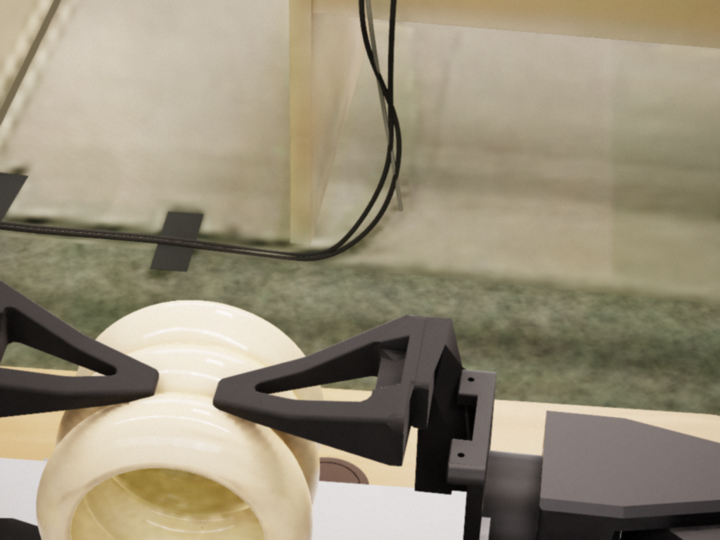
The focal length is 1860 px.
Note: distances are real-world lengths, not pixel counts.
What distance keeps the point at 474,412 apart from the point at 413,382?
0.065 meters

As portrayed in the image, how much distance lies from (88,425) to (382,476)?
0.393m

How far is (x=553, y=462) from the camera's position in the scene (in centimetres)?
67.5

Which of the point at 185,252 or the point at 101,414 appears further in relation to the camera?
the point at 185,252

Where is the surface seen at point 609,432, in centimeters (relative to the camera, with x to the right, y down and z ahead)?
(9.3, 6.1, 69.0)

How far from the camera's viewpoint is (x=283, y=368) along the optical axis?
687mm

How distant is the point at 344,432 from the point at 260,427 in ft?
0.147

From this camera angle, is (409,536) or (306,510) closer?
(306,510)

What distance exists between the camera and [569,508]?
65.7 centimetres

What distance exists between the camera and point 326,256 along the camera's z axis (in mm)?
2380

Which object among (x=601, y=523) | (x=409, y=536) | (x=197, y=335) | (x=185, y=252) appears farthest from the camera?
(x=185, y=252)

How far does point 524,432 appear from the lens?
42.66 inches

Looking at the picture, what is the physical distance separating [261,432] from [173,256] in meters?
1.721

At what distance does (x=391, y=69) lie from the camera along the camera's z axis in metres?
2.176

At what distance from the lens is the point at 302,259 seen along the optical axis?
7.829 ft

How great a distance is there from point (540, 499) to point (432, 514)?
0.343 m

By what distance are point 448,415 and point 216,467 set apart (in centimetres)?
9.1

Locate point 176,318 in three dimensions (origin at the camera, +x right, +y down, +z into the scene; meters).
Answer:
(-0.072, 0.019, 0.724)

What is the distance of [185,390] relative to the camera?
2.266ft

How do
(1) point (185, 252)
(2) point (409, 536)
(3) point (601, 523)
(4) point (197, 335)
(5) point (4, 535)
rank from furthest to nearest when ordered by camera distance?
(1) point (185, 252)
(2) point (409, 536)
(5) point (4, 535)
(4) point (197, 335)
(3) point (601, 523)

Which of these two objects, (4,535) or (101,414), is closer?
(101,414)

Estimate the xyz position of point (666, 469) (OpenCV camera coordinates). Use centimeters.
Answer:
(11.1, 7.2, 67.3)

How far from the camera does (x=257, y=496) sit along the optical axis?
26.50 inches
